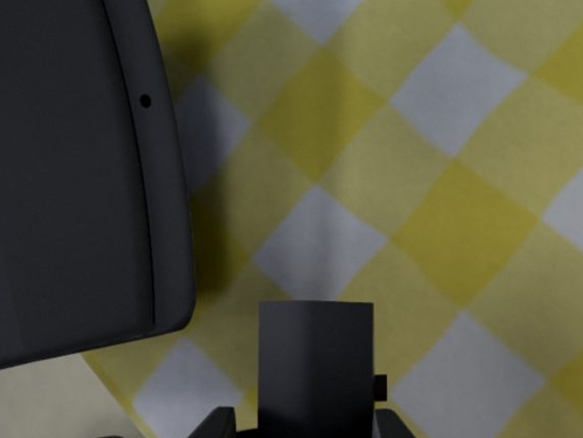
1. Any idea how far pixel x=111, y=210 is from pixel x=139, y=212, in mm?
7
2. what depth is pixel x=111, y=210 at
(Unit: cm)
17.7
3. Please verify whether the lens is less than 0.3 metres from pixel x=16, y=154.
yep
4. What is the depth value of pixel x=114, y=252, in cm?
17.7
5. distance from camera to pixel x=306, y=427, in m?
0.110
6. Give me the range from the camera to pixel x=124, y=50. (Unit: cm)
18.4
